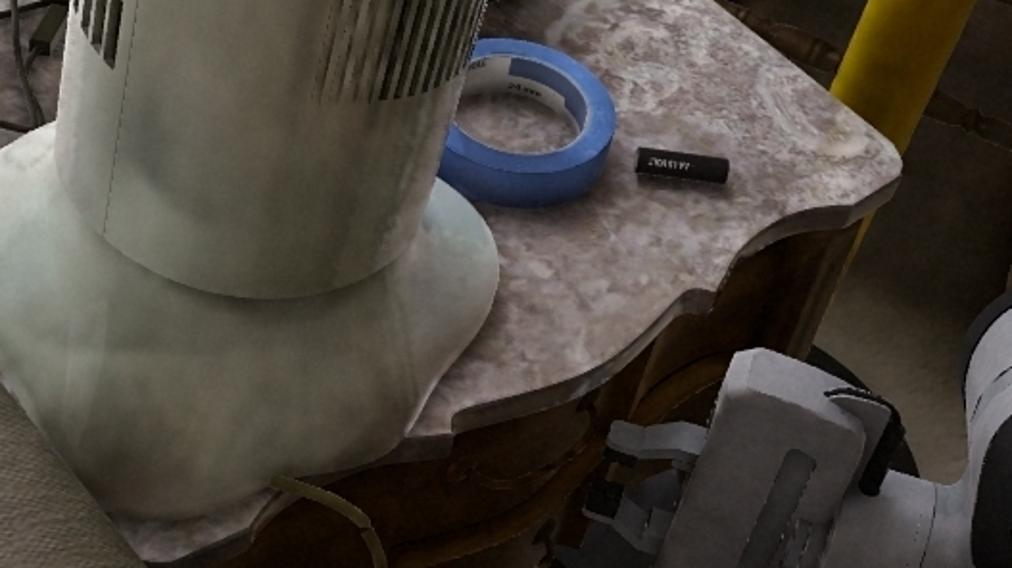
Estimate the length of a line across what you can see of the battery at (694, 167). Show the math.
Actual size ≈ 5.2 cm
Edge pixels: (633, 159), (729, 172)
Size in the image = √((729 - 633)² + (172 - 159)²) = 97 px
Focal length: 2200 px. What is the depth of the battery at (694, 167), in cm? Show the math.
Depth = focal length · actual size / size in the image = 2200 · 5.2 / 97 = 117.9 cm
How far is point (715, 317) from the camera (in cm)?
125.6
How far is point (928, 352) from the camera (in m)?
1.920
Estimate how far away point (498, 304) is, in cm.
110.8
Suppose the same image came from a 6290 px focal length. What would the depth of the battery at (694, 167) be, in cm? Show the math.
Depth = focal length · actual size / size in the image = 6290 · 5.2 / 97 = 337.2 cm
